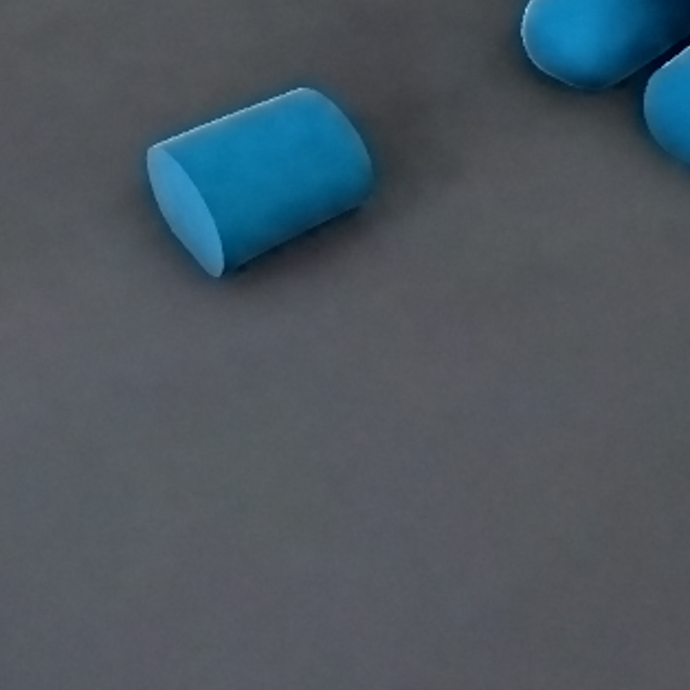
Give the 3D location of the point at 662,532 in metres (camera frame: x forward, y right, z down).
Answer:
(0.195, 0.048, 0.028)

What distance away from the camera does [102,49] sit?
0.283m

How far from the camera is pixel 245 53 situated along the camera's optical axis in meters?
0.281

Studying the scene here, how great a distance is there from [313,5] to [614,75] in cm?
7.5

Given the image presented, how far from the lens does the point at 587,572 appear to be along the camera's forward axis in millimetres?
190

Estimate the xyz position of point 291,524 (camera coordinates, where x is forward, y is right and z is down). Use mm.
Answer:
(196, -8, 28)

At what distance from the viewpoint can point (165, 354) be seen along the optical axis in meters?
0.220

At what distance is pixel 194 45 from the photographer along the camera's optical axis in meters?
0.283

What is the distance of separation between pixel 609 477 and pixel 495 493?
1.8 cm

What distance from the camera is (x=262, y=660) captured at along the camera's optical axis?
181mm

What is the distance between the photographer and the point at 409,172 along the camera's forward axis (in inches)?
9.92

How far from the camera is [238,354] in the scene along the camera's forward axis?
0.721 ft

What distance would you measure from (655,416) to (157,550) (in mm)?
84

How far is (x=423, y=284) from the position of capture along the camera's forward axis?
231mm

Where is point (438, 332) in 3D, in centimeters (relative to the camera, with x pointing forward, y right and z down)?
(22.3, 1.6, -0.2)
